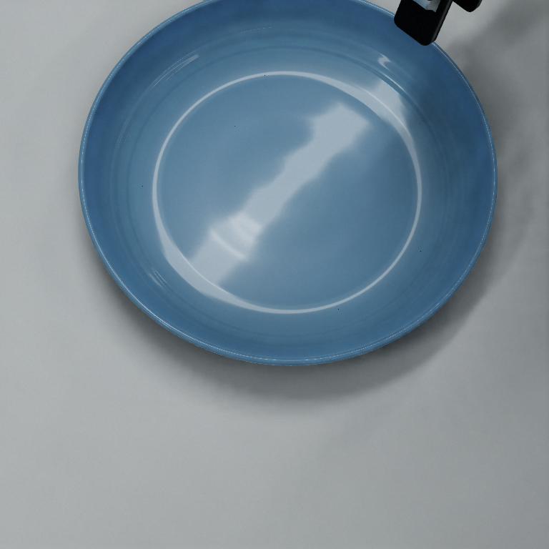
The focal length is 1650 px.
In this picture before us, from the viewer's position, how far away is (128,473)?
0.751 m

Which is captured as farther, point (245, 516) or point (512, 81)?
point (512, 81)

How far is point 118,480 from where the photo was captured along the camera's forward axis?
0.750 m

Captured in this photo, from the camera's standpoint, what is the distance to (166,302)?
2.535 ft

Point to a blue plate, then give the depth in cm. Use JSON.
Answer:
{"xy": [277, 247], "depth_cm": 79.0}

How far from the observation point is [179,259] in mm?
788

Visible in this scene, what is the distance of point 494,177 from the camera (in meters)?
0.780

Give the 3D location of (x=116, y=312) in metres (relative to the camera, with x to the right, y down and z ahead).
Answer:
(-0.075, 0.018, 0.781)

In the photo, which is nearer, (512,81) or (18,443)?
(18,443)

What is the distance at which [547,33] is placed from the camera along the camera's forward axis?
84.4 cm

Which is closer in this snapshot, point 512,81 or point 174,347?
point 174,347

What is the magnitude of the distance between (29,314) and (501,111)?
0.836 feet

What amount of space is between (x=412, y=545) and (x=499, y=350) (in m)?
0.103

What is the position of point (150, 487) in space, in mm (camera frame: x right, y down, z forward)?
(-56, 97, 749)

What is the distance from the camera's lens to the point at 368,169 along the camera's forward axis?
807 millimetres

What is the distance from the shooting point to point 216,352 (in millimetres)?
744

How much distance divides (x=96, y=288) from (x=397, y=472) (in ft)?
0.548

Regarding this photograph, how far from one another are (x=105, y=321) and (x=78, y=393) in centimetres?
3.8
